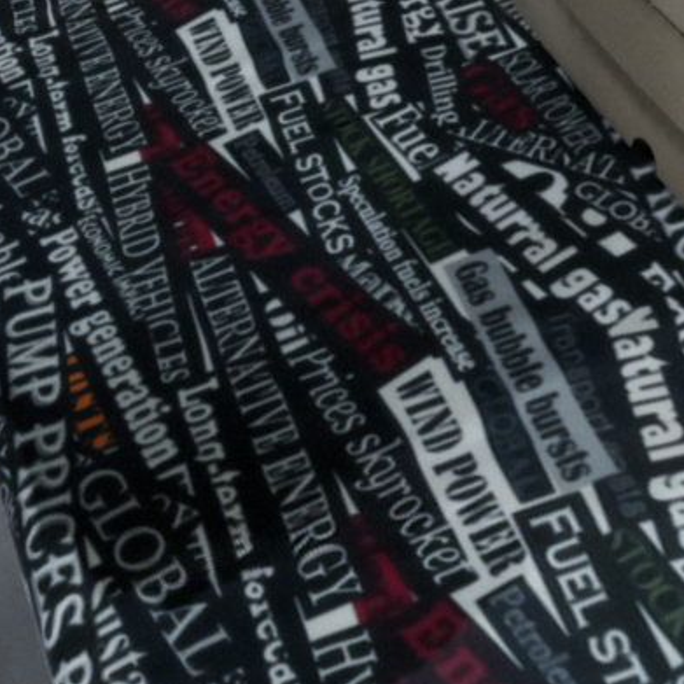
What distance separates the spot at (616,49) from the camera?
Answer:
In camera coordinates, the spot at (616,49) has a depth of 29.2 in.
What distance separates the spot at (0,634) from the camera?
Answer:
In camera coordinates, the spot at (0,634) has a depth of 55.7 in.
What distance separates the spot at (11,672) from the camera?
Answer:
In camera coordinates, the spot at (11,672) has a depth of 54.4 in.
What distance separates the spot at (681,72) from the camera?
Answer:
In camera coordinates, the spot at (681,72) has a depth of 27.0 in.
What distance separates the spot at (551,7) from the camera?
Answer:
In camera coordinates, the spot at (551,7) has a depth of 32.1 in.
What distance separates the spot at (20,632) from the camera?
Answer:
In camera coordinates, the spot at (20,632) has a depth of 55.6 in.
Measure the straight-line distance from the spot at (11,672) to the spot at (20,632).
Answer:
The 3D distance between the spot at (11,672) and the spot at (20,632) comes to 1.7 in.
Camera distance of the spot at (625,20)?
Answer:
Seen from the camera, the spot at (625,20) lies at a depth of 28.6 in.
